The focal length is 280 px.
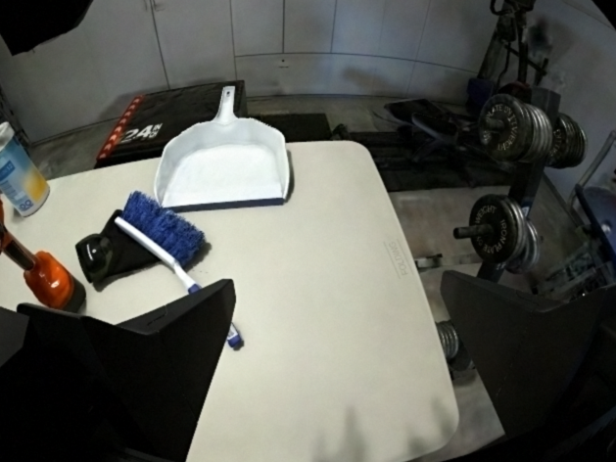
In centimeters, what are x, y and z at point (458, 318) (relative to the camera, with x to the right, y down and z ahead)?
(5.7, 3.3, 9.1)

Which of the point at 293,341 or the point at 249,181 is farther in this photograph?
the point at 249,181

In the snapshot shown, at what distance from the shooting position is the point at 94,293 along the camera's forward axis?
1.181ft

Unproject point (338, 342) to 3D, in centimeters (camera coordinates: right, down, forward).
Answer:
(4.0, 14.9, 35.4)

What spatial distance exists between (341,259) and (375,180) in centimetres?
19.5

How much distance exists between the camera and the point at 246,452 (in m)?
0.261

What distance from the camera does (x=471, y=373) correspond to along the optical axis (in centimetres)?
108.5

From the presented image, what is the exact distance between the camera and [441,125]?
1.270 m

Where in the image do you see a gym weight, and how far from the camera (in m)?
(501, 108), 0.401 m

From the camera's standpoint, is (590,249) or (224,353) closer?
(224,353)

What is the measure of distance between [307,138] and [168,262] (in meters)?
1.775

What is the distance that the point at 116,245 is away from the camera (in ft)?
1.293

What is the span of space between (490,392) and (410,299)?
0.342m

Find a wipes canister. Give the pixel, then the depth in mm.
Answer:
[18, 168], 362 mm

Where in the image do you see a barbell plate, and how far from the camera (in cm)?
(560, 132), 39.9 cm

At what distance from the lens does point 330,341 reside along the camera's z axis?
1.163 ft

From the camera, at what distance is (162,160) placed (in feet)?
1.571

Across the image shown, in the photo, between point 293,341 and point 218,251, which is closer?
point 293,341

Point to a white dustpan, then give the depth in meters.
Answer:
(258, 155), 0.553 meters

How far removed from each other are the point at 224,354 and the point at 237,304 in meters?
0.074

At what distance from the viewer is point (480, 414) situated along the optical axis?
959 millimetres
